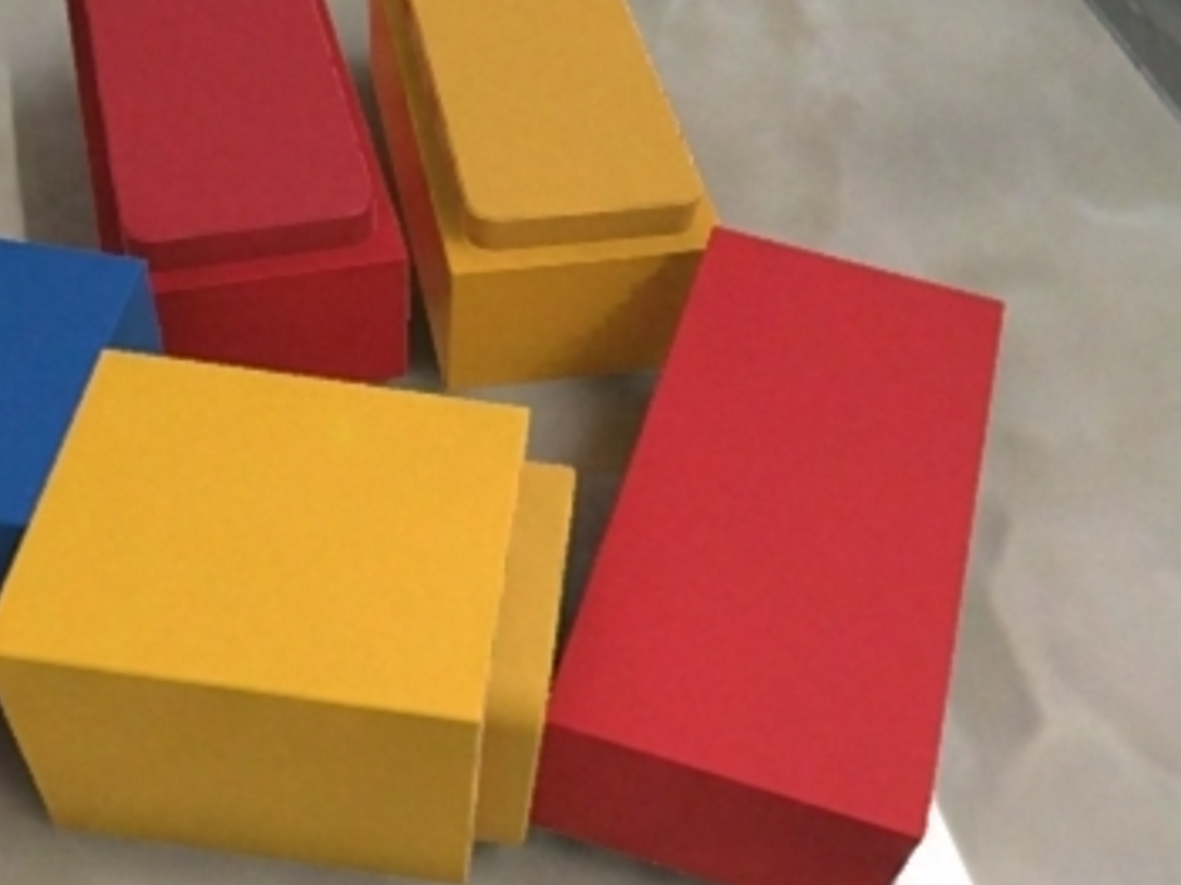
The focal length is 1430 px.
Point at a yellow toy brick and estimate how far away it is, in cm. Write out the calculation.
Pixel: (341, 630)
Edge pixels: (7, 577), (551, 654)
Size in the image = sqrt((551 - 7)**2 + (654 - 577)**2) = 549 px
Physical size ~ 4.3 cm
Distance = focal length * physical size / size in the image = 1430 * 4.3 / 549 = 11.2 cm
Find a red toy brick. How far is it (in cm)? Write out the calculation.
Pixel: (849, 412)
Edge pixels: (612, 513), (958, 624)
Size in the image = sqrt((958 - 612)**2 + (624 - 513)**2) = 363 px
Physical size ~ 3.2 cm
Distance = focal length * physical size / size in the image = 1430 * 3.2 / 363 = 12.6 cm
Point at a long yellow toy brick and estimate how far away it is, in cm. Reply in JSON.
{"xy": [486, 72], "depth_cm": 16.8}
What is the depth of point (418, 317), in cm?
17.7
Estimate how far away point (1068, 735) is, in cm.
14.7
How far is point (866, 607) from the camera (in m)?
0.125
